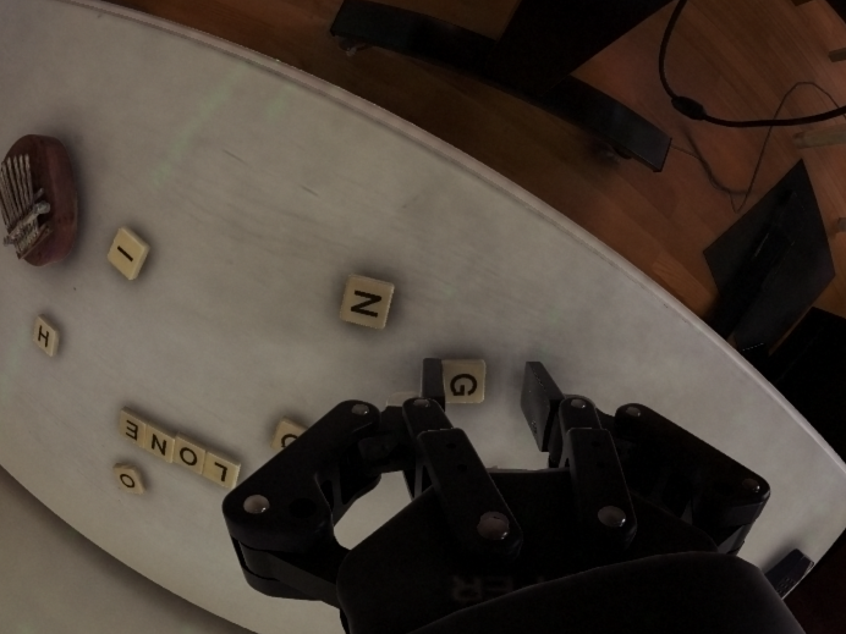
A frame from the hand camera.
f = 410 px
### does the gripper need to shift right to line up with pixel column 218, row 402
no

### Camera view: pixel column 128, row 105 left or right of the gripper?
left

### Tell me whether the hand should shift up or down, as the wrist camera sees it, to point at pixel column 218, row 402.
down

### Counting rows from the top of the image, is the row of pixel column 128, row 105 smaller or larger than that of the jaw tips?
smaller

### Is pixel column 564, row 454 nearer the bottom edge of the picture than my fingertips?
yes

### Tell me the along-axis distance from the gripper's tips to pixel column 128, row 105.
roughly 0.8 cm

